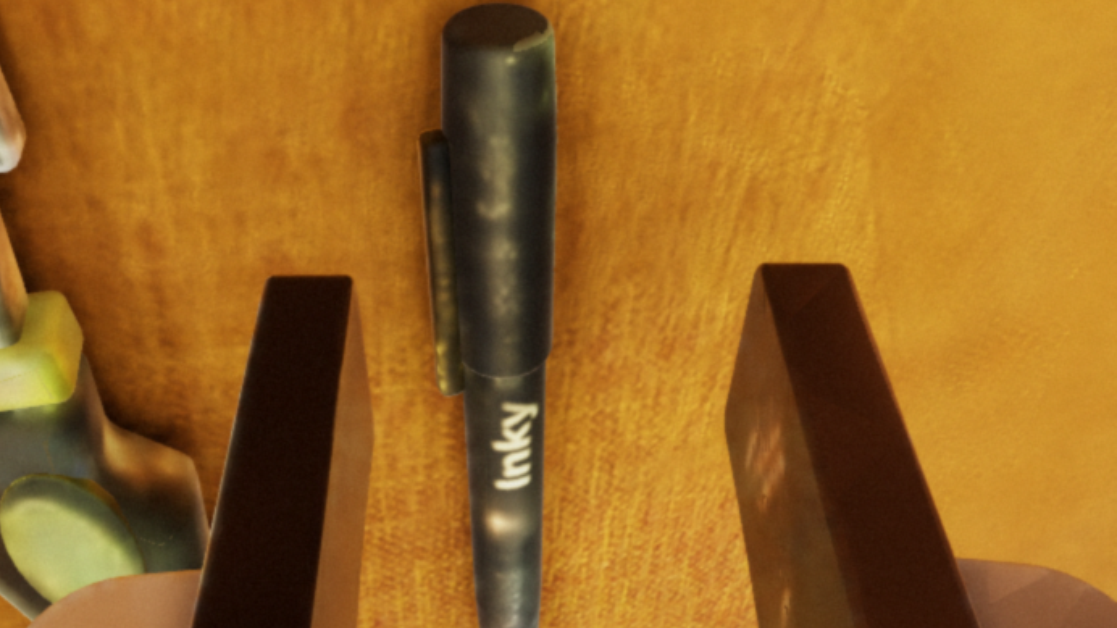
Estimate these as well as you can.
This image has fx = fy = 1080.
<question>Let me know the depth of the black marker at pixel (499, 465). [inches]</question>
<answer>About 6.5 inches from the camera.</answer>
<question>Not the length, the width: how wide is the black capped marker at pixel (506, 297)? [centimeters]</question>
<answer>Around 1.7 centimeters across.</answer>
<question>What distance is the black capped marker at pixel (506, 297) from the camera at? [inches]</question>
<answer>Estimated at 5.7 inches.</answer>
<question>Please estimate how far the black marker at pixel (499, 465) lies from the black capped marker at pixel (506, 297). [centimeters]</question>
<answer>Roughly 3.5 centimeters in a straight line.</answer>
